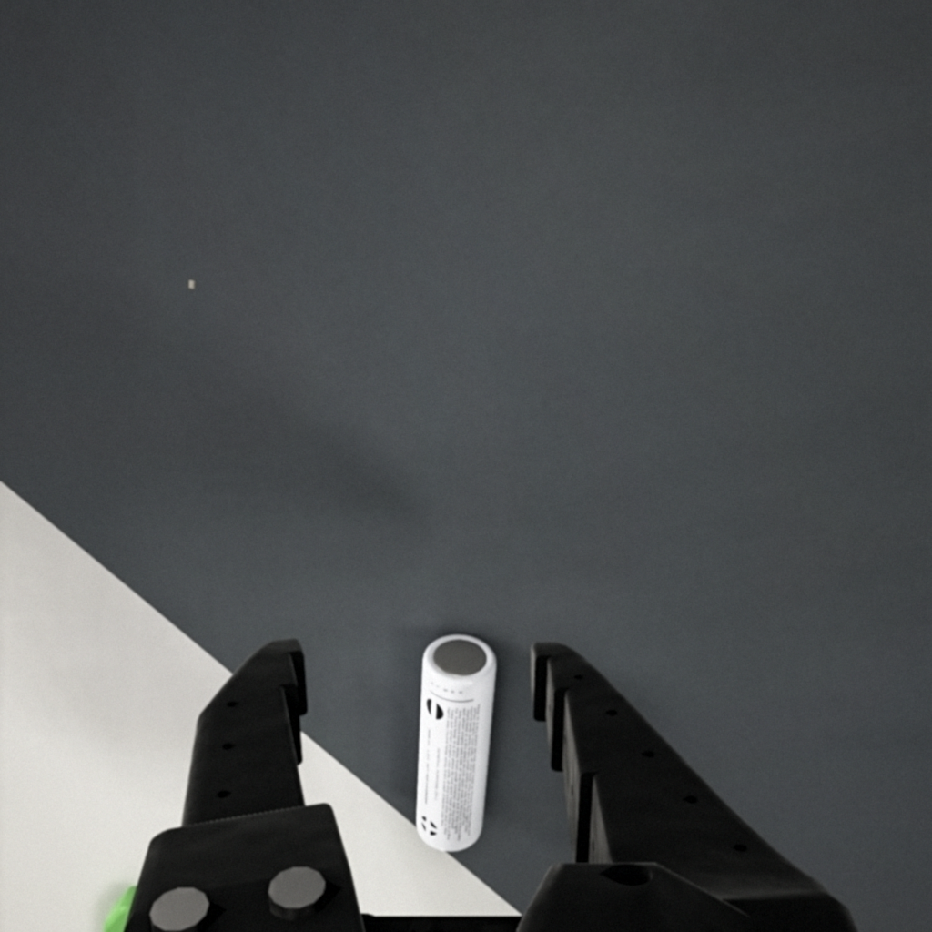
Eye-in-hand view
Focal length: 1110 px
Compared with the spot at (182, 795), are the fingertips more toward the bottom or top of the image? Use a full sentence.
The fingertips are nearer the top of the image than the spot at (182, 795).
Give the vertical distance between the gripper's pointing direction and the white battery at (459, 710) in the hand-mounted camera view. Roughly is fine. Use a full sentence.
In the gripper's frame, the white battery at (459, 710) sits relative to its pointing line, up or down, at 3 cm down.
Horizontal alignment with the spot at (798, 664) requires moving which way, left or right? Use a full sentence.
The side of the gripper that the spot at (798, 664) is on is the right.
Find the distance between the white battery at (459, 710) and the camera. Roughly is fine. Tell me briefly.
The white battery at (459, 710) sits 21 cm from the camera.
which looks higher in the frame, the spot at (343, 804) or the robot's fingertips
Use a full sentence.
The robot's fingertips are higher in the frame.
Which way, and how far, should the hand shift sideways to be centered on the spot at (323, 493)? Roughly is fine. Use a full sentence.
The left/right displacement of the spot at (323, 493) relative to the tool tip is 2 cm to the left.
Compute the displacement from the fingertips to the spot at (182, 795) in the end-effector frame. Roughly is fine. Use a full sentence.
The hand-frame displacement from the fingertips to the spot at (182, 795) is 6 cm to the left, 8 cm down and 7 cm forward.
